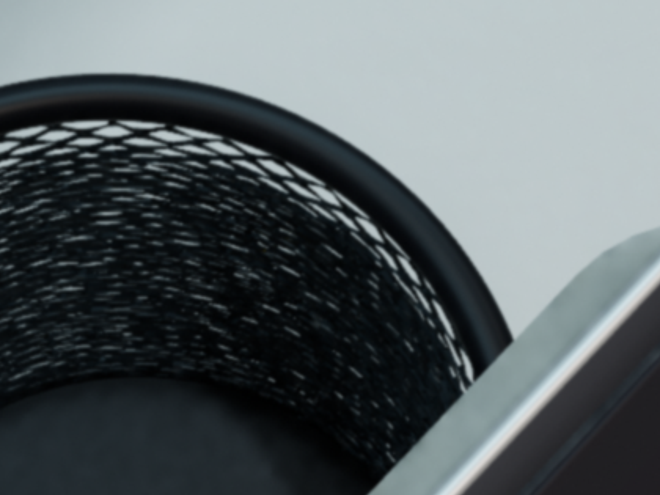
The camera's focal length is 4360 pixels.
distant one of the surface at 343,106, the surface at 539,483:
The surface at 343,106.
the surface at 590,8 or the surface at 619,486 farther away:
The surface at 590,8.
distance the surface at 285,322 to the surface at 590,8:
0.08 m.
distance the surface at 388,330 to the surface at 539,483:
0.18 m.
the surface at 285,322 depth from viewpoint:
0.52 m.
distance from camera to the surface at 200,365:
0.55 m.
Distance (the surface at 619,486, the surface at 343,106):
0.26 m.
range to the surface at 388,330:
0.49 m.
